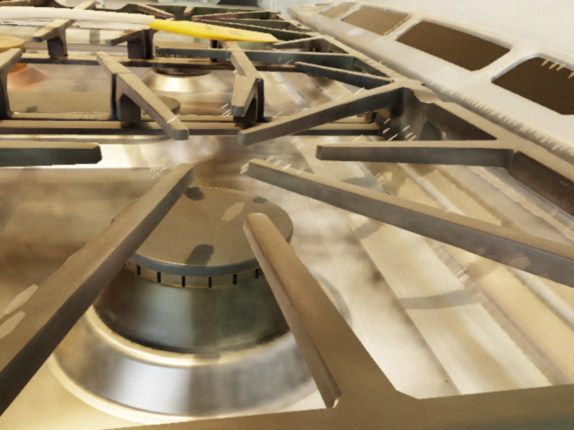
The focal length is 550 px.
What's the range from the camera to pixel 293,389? 7.7in
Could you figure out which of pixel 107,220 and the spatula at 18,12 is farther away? the spatula at 18,12
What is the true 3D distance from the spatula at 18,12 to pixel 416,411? 18.8in
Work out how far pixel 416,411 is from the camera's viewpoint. 3.4in
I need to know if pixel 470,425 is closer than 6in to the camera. yes
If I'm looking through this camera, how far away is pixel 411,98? 12.6in
